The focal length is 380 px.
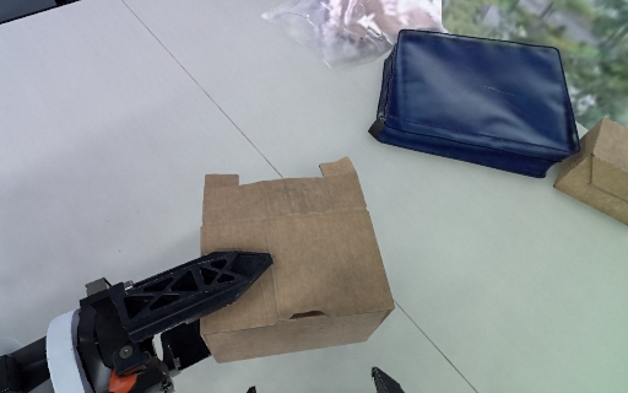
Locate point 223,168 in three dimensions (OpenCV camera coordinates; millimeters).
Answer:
(-103, -32, 436)

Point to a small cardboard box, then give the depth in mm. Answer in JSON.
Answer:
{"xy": [323, 238], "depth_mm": 226}

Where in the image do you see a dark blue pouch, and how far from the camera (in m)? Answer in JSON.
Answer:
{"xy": [471, 97], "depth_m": 0.458}

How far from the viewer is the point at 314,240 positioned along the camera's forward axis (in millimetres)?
225

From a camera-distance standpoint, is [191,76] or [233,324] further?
[191,76]

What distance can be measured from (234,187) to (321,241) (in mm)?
70

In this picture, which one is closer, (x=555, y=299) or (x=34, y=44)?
(x=555, y=299)

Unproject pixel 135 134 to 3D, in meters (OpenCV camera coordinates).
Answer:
(-0.211, -0.073, 0.450)

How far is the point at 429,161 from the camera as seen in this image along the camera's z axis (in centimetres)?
46.9

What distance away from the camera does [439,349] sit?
0.355 m

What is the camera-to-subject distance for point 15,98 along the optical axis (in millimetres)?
461

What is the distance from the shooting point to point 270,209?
0.772ft

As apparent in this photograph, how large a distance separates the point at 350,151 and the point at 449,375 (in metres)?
0.260

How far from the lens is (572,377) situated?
352 millimetres

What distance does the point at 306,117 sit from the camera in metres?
0.488

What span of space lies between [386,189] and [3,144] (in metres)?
0.435

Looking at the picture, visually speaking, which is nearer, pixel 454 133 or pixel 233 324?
pixel 233 324

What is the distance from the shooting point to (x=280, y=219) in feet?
0.756

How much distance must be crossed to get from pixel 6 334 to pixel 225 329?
0.263m
